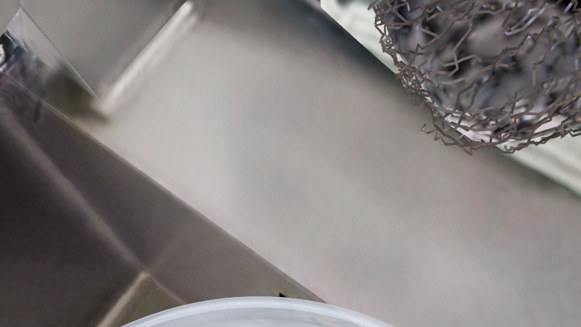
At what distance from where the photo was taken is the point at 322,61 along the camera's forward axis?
199mm

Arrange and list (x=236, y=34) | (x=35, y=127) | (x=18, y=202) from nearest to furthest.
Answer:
1. (x=236, y=34)
2. (x=35, y=127)
3. (x=18, y=202)

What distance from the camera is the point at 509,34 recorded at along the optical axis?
0.147 meters

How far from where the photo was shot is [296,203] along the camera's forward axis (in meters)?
0.184

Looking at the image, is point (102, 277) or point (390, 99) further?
point (102, 277)

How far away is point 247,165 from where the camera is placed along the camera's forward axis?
0.190 m

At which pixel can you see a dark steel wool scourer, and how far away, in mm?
(489, 86), 151 mm

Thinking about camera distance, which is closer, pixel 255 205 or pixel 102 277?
pixel 255 205

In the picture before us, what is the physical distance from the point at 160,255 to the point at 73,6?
145mm

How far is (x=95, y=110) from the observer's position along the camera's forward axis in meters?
0.202

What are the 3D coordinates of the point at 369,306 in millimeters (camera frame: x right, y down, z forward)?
(19, 34, 172)

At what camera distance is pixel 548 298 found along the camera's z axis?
6.60 inches

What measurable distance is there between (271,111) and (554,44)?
0.077 m

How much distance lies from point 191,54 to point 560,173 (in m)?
0.104

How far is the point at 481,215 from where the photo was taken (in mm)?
177

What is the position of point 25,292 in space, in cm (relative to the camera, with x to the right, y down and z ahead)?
(-11.4, 5.6, 31.0)

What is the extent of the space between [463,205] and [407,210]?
14 millimetres

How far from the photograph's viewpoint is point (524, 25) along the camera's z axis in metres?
0.146
